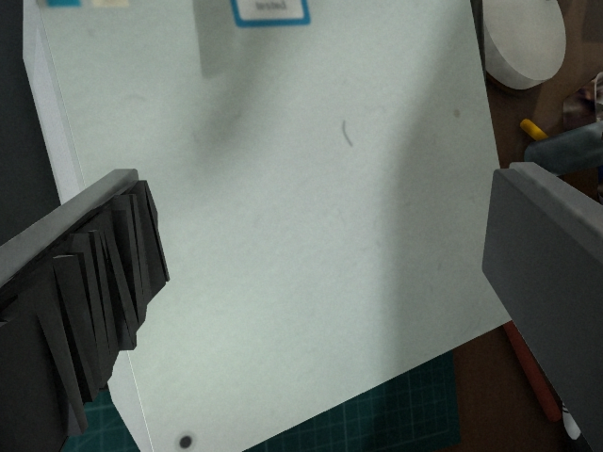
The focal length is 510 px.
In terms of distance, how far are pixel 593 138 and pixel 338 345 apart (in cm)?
29.2

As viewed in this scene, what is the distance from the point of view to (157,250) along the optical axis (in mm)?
85

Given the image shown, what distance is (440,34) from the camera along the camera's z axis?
19.3 cm

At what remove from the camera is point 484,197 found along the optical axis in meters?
0.202

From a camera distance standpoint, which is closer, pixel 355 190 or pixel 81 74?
pixel 81 74

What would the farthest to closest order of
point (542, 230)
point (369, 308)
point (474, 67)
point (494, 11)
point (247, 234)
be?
point (494, 11) > point (474, 67) > point (369, 308) > point (247, 234) > point (542, 230)

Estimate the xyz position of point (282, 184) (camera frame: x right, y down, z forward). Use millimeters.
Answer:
(-6, -13, 159)

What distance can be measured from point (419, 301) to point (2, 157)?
0.171m

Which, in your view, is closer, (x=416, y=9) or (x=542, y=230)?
(x=542, y=230)

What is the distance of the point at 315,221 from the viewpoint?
0.165 meters

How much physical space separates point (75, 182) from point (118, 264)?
0.289ft

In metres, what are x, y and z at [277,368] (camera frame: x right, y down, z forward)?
(-0.007, 0.044, 0.157)

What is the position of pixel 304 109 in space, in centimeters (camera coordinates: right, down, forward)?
(0.1, -3.8, 16.4)

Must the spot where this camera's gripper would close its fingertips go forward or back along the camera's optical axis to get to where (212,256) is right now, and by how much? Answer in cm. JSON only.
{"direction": "forward", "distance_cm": 6.0}

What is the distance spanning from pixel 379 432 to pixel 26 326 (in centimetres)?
28.8

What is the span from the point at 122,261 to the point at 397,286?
0.123 meters

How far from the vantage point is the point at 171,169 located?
143 mm

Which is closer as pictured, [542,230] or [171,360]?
[542,230]

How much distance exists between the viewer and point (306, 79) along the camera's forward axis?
0.164m

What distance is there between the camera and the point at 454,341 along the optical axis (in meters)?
0.193

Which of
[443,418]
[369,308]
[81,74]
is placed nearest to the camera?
[81,74]

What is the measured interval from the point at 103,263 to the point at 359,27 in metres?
0.139

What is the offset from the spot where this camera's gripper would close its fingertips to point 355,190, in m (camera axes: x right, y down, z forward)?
(0.015, -0.012, 0.085)

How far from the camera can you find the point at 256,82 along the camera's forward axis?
156 mm

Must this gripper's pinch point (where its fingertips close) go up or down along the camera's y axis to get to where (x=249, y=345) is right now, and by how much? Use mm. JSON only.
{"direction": "down", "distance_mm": 36}

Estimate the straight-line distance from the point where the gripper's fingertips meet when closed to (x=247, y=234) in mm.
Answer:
69

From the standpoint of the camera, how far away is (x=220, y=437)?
148 millimetres
